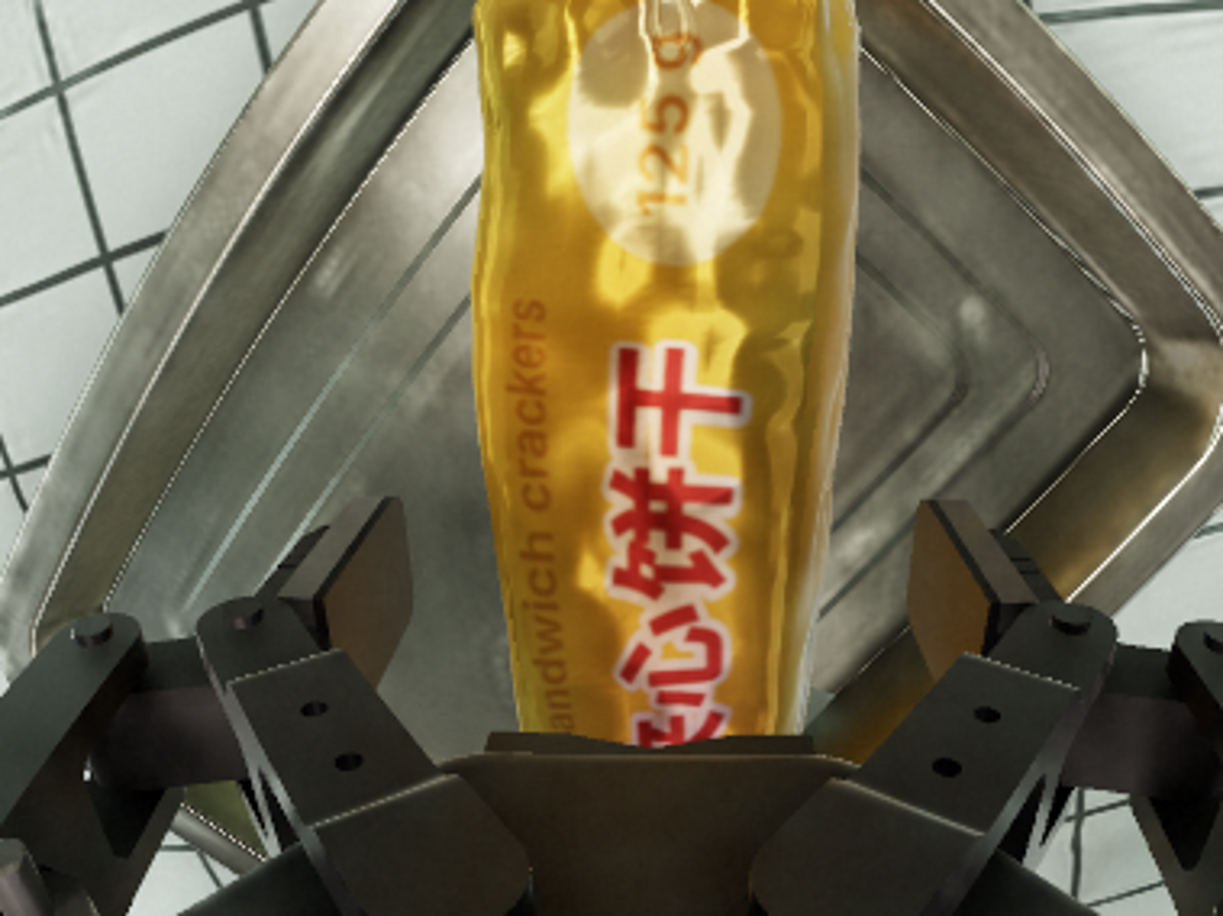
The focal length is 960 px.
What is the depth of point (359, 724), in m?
0.078
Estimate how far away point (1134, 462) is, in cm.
17.0
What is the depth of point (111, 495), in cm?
16.8
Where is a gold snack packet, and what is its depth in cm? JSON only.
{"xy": [627, 243], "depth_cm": 11.6}
